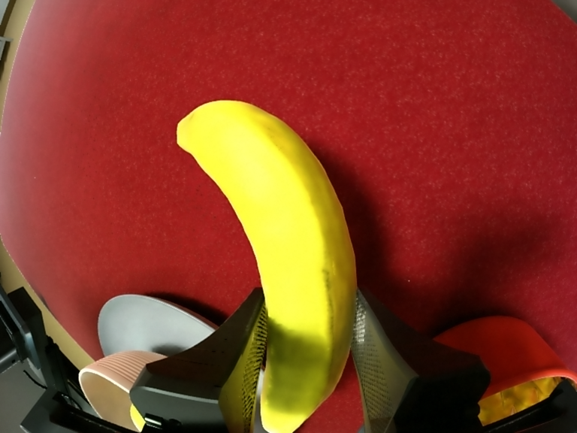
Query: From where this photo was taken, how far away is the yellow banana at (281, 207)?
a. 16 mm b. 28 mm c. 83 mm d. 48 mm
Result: c.
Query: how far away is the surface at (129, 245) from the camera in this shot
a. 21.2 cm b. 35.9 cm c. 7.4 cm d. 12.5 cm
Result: a.
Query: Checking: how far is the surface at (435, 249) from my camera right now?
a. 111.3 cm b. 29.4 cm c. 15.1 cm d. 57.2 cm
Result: c.
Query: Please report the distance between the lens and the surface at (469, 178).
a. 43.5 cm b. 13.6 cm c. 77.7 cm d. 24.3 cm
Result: b.
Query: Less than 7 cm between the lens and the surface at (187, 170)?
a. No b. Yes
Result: a.
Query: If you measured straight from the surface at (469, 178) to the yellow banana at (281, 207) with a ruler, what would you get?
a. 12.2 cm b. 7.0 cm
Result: a.
